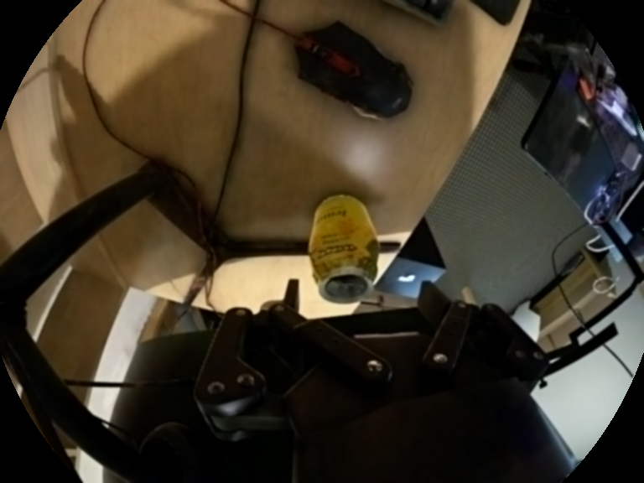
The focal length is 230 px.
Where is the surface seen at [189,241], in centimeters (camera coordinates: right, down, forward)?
(-22.2, -0.1, 34.9)

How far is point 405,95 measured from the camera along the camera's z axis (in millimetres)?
175

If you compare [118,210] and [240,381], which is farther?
[118,210]

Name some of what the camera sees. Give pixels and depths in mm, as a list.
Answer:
- black computer mouse (351,65): 153 mm
- black cable (251,31): 147 mm
- yellow can (346,224): 246 mm

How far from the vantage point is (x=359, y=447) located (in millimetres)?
32

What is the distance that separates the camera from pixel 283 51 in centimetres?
16.8

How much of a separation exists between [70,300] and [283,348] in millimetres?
726

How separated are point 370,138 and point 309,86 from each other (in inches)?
3.39

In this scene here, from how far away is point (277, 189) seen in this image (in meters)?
0.28

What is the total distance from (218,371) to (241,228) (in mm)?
285

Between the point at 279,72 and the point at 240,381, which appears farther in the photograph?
the point at 279,72

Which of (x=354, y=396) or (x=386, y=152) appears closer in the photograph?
(x=354, y=396)

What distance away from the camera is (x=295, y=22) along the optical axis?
147 mm

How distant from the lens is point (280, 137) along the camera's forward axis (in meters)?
0.23

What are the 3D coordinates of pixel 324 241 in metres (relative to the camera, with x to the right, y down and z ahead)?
(0.003, 0.000, 0.238)

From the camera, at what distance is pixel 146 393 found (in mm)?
218

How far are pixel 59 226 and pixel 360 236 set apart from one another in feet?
0.97

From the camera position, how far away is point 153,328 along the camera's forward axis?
0.98m
